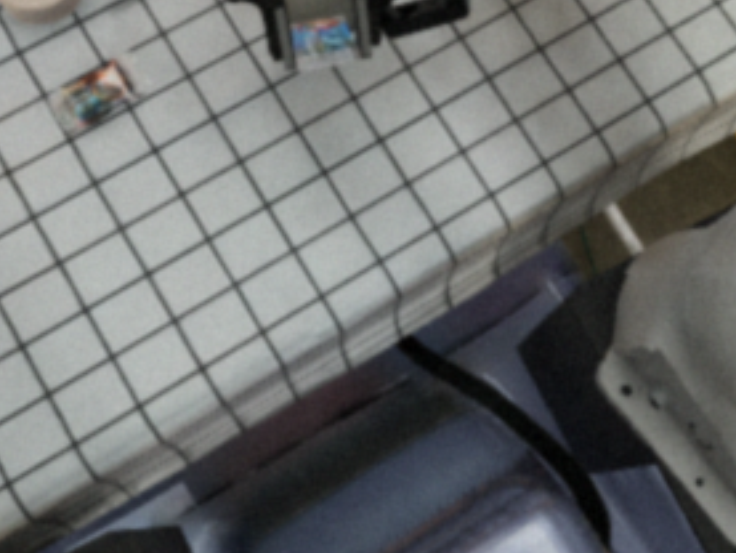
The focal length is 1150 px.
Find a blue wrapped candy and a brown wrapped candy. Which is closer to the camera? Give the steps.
Blue wrapped candy: at (328, 43), depth ≈ 65.2 cm
Brown wrapped candy: at (89, 110), depth ≈ 81.6 cm
Depths: 65.2 < 81.6
Closer: blue wrapped candy
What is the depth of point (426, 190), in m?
0.830
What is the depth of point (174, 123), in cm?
82.5
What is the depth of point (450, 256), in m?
0.820
